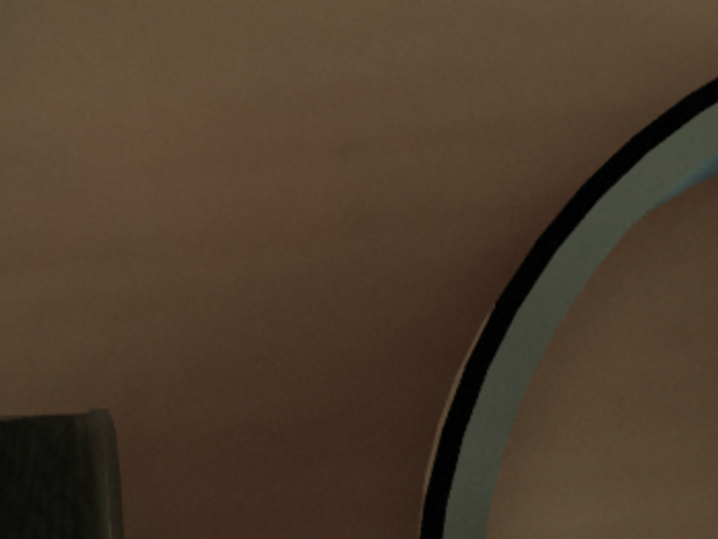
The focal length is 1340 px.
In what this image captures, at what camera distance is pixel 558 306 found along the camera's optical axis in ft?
0.292

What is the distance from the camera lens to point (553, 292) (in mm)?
89

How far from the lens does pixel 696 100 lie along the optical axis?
0.090 metres

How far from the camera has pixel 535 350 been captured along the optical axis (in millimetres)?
89

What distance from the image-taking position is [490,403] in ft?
0.290

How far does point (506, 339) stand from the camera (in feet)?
0.292

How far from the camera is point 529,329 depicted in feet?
0.292

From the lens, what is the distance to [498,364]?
0.291 ft

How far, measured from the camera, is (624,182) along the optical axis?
0.090m

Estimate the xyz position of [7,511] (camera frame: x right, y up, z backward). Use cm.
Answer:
(-1.6, -1.1, -6.1)
